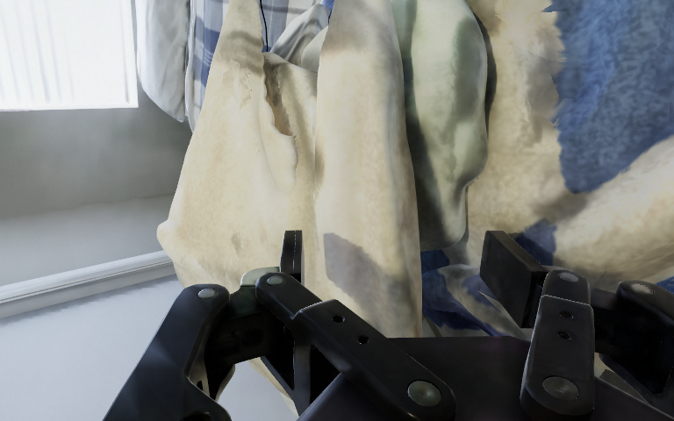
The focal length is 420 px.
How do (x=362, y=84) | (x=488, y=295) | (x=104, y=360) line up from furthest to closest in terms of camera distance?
(x=104, y=360)
(x=488, y=295)
(x=362, y=84)

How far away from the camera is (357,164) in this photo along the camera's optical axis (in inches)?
6.49

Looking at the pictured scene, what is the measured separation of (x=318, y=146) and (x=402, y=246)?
0.053 metres

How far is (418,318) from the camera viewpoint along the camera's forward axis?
17.4 cm

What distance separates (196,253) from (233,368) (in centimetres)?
12.2

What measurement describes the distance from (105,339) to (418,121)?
4.656 feet

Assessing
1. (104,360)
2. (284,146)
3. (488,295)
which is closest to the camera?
(488,295)

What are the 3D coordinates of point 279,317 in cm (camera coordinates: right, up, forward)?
(-1.5, -2.8, 10.9)

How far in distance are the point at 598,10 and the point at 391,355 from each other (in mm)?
174

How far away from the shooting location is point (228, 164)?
225mm

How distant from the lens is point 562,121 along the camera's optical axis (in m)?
0.170

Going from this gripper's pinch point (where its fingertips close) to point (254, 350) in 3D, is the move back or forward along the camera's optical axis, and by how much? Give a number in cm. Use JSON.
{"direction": "back", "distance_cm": 5.9}

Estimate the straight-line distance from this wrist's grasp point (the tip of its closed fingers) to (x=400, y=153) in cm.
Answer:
3.8

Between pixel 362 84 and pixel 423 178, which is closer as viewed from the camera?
pixel 362 84

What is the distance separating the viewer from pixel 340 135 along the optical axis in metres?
0.164

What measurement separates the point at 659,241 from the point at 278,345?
136mm

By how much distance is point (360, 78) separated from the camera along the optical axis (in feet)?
0.519

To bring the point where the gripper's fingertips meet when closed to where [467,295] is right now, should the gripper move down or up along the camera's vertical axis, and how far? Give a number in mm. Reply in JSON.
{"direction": "down", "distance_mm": 24}

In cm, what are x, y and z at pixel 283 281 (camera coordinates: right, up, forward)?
(-1.5, -2.0, 11.9)

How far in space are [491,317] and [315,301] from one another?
100 mm

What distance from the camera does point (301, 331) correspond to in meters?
0.100

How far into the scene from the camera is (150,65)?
1.387 metres

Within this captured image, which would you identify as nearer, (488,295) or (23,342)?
(488,295)

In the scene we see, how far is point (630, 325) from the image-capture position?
4.69 inches

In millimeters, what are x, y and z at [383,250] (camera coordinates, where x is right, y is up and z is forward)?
(18, -16, 162)

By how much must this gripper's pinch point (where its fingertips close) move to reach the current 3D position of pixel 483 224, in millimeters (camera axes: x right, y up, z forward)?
(43, 8, 11)

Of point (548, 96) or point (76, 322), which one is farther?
point (76, 322)
